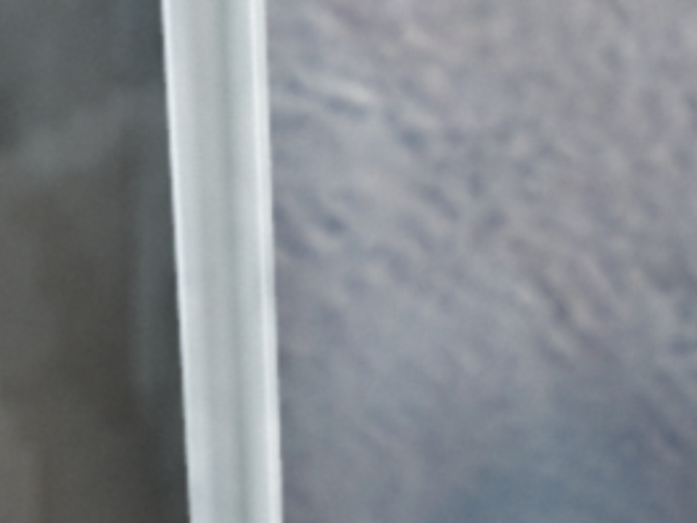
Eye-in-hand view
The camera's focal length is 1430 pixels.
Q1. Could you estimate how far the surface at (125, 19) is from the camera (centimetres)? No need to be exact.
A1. 15 centimetres

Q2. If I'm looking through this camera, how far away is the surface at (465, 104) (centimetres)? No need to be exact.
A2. 15 centimetres

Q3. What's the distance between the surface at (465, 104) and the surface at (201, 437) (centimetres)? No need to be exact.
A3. 5 centimetres

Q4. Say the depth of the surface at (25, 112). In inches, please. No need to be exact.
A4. 6 inches

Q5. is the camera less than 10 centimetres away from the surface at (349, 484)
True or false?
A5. false

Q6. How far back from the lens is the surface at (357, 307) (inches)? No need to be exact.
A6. 6 inches

